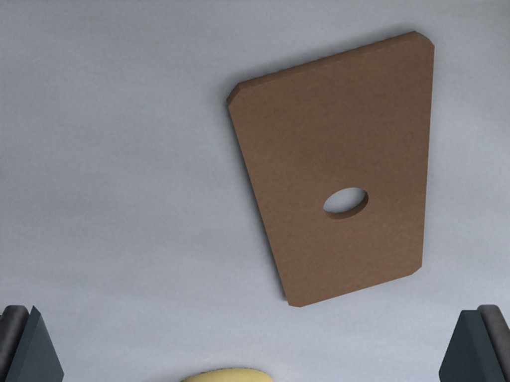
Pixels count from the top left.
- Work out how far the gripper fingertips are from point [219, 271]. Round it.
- About 9 inches.
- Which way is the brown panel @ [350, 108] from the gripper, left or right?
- Right.
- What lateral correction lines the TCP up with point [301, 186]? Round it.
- Right 1 inch.
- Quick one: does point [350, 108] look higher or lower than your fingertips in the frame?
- In the frame, point [350, 108] appears higher than the fingertips.
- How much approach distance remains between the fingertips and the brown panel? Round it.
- About 6 inches.
